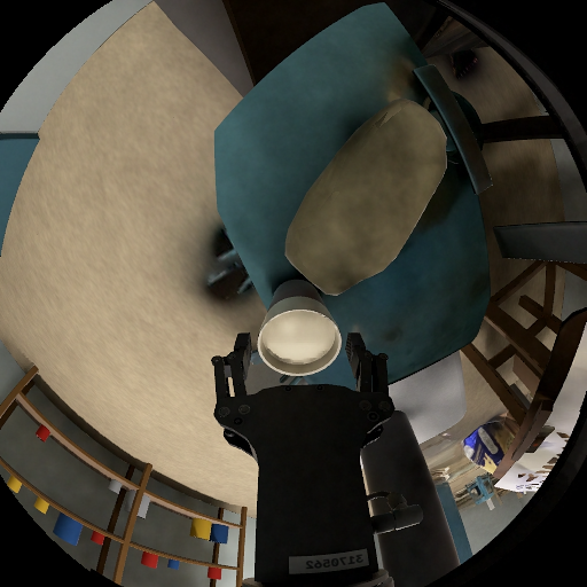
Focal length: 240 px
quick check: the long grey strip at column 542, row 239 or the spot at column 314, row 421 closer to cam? spot at column 314, row 421
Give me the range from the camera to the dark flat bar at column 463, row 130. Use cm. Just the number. 13.2
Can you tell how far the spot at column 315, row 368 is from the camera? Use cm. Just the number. 18.2
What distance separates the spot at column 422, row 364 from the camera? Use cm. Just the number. 28.5
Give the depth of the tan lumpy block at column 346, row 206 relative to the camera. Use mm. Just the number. 128
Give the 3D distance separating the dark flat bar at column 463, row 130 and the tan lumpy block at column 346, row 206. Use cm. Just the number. 14.6
